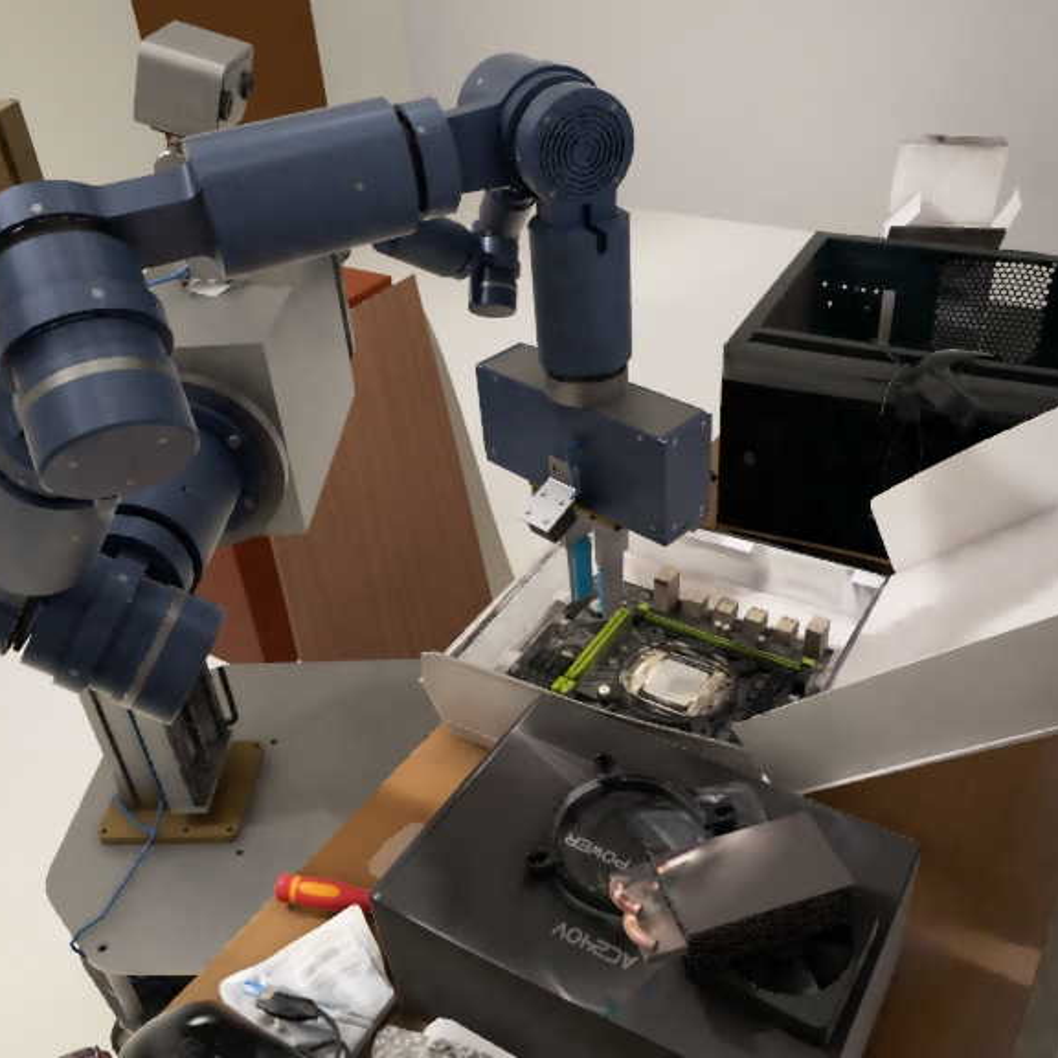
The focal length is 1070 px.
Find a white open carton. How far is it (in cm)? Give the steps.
Location: (943, 208)
Edge pixels: (893, 182), (1019, 194)
Apparent size = √((1019 - 893)² + (194 - 182)²) = 127 px
Actual size ≈ 13.3 cm
Depth = focal length · actual size / apparent size = 1070 · 13.3 / 127 = 112.1 cm
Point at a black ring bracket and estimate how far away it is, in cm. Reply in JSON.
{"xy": [711, 816], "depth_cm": 57.7}
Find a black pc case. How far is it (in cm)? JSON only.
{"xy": [860, 403], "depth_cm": 84.4}
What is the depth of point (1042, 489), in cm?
72.2
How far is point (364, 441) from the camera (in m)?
2.092
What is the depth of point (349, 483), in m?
2.053
